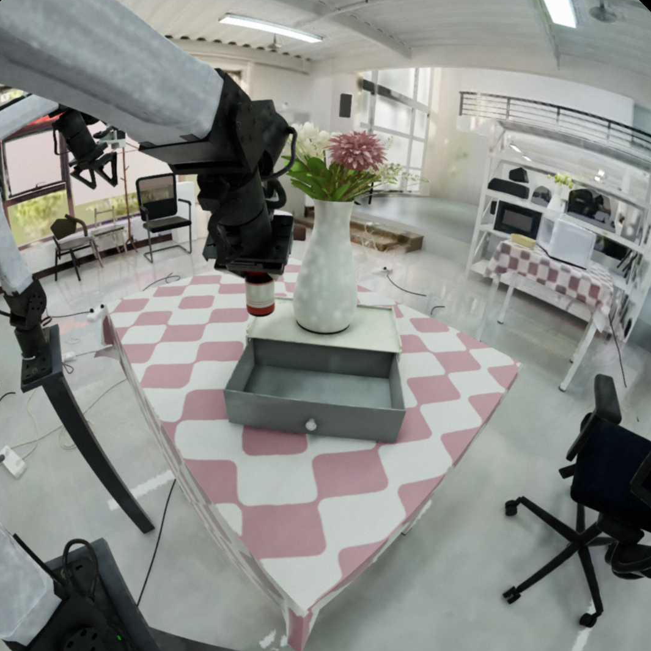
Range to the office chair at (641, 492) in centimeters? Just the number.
43.5
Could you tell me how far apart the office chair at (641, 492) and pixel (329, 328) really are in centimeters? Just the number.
89.6
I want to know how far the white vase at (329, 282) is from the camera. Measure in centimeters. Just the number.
45.7
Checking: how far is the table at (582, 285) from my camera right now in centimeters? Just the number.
145.7
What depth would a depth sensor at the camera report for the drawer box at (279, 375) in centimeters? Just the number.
50.6
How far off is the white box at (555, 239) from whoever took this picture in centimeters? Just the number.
157.4
